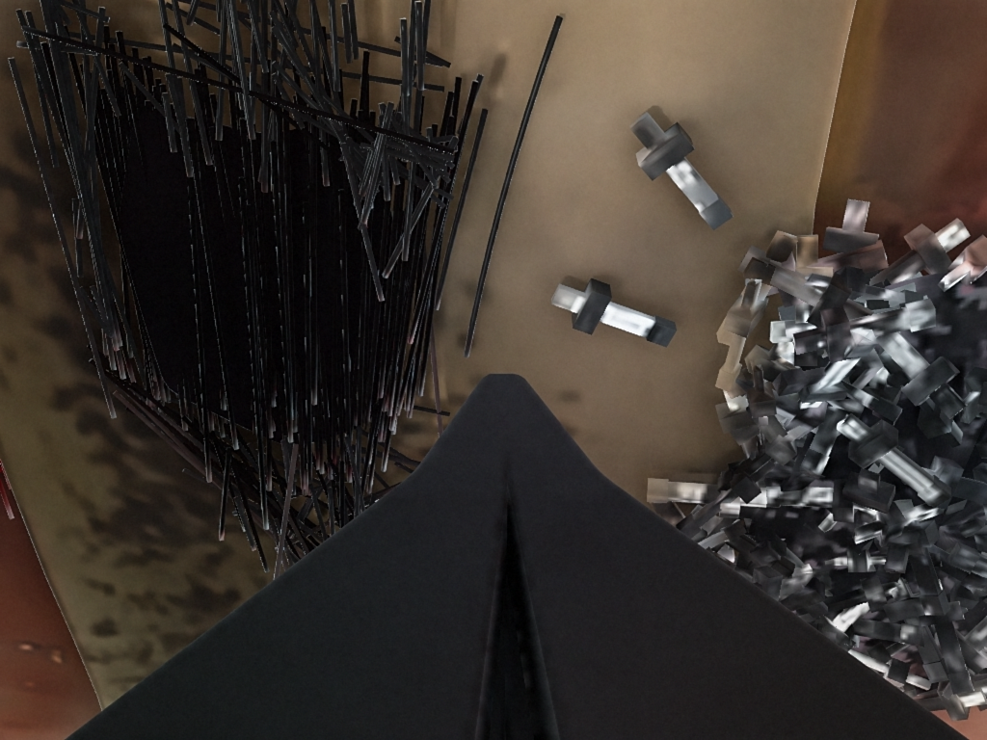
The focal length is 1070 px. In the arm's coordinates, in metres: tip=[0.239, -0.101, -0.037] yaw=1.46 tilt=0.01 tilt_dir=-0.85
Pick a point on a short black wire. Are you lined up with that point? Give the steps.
Short black wire: pixel (536, 90)
Where the gripper would land: (503, 227)
Gap right in the picture ~ 0.005 m
Gap up in the picture ~ 0.022 m
Picture right, in the arm's axes = (cos(yaw), sin(yaw)) = (cos(1.46), sin(1.46)) = (0.111, 0.994)
Picture up, in the arm's axes = (-sin(yaw), cos(yaw)) = (-0.994, 0.111)
Move = gap right * picture right + gap up * picture up = 0.005 * (0.111, 0.994) + 0.022 * (-0.994, 0.111) = (-0.021, 0.007) m
Goal = tip + move = (0.239, -0.101) + (-0.021, 0.007) = (0.218, -0.094) m
Distance to move = sqrt((-0.021)**2 + 0.007**2) = 0.022 m
Lined up (within 0.02 m)? 0.022 >= 0.02, so no
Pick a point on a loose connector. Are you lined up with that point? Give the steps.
Loose connector: pixel (646, 326)
Where the gripper would land: (503, 227)
Gap right in the picture ~ 0.022 m
Gap up in the picture ~ -0.016 m
Picture right, in the arm's axes = (cos(yaw), sin(yaw)) = (cos(1.46), sin(1.46)) = (0.111, 0.994)
Picture up, in the arm's axes = (-sin(yaw), cos(yaw)) = (-0.994, 0.111)
Move = gap right * picture right + gap up * picture up = 0.022 * (0.111, 0.994) + (-0.016) * (-0.994, 0.111) = (0.018, 0.020) m
Goal = tip + move = (0.239, -0.101) + (0.018, 0.020) = (0.257, -0.081) m
Distance to move = sqrt(0.018**2 + 0.020**2) = 0.027 m
Lined up (within 0.02 m)? 0.027 >= 0.02, so no
